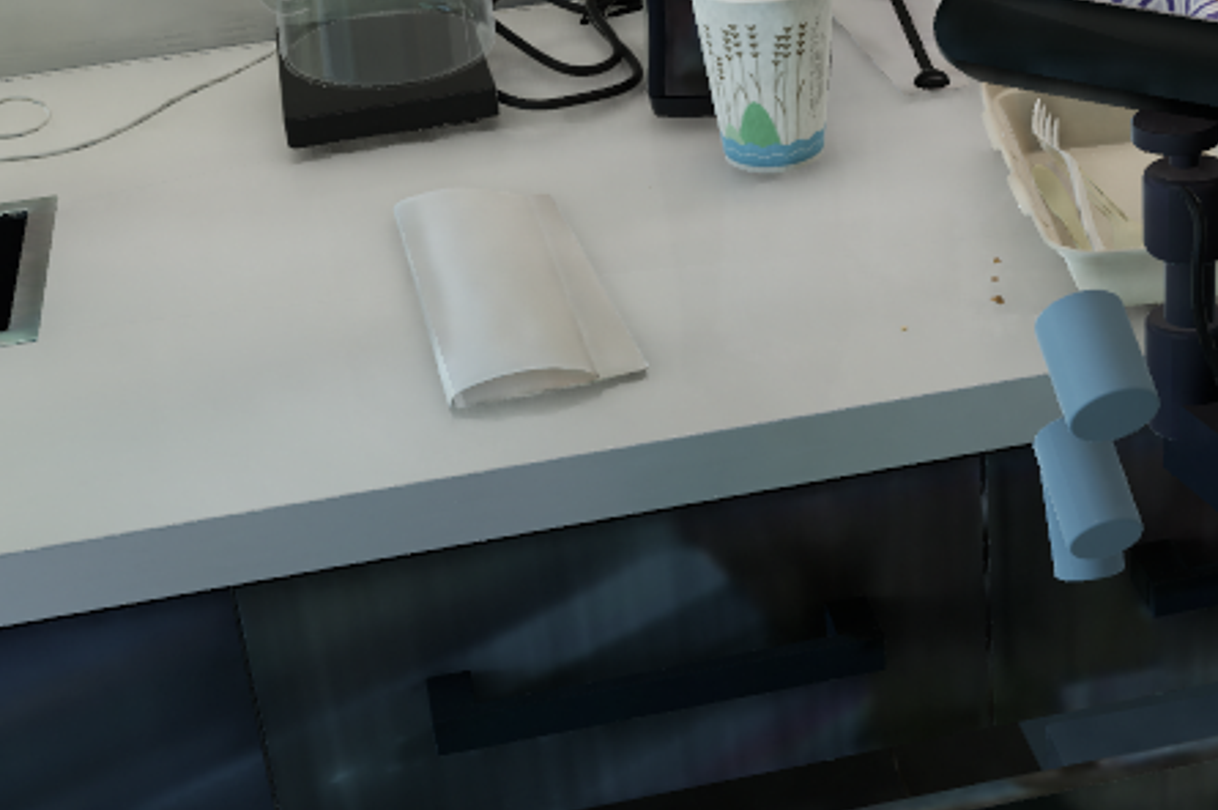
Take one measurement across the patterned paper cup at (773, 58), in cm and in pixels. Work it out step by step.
Physical size ~ 7.2 cm
Edges: (703, 58), (828, 58)
Apparent size = 828 - 703 = 125 px
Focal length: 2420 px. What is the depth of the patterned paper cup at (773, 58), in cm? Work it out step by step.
Depth = focal length * physical size / apparent size = 2420 * 7.2 / 125 = 139.4 cm
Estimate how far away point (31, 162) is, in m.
1.479
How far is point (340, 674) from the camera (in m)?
1.178
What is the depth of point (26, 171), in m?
1.469
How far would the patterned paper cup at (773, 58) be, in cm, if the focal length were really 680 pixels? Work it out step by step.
Depth = focal length * physical size / apparent size = 680 * 7.2 / 125 = 39.2 cm
